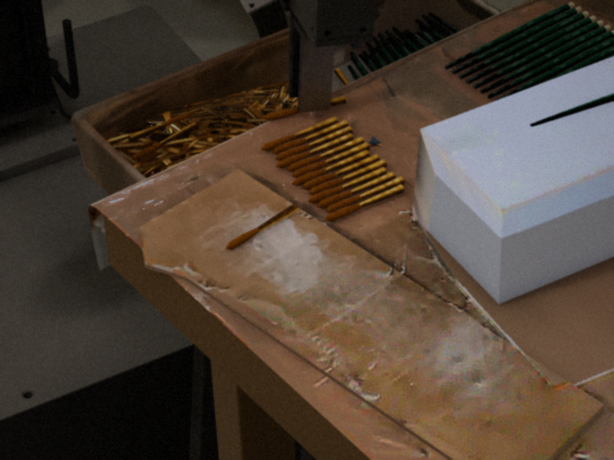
- the brown cardboard strip seen at (391, 341) depth: 1.4 m
- the white box seen at (492, 192) depth: 1.4 m
- the dark green stick seen at (494, 94) depth: 1.6 m
- the surface at (392, 334) depth: 1.4 m
- the surface at (159, 260) depth: 1.5 m
- the brown tray seen at (225, 81) depth: 1.9 m
- sensor-to-surface at (29, 270) distance: 2.2 m
- depth at the surface at (337, 280): 1.5 m
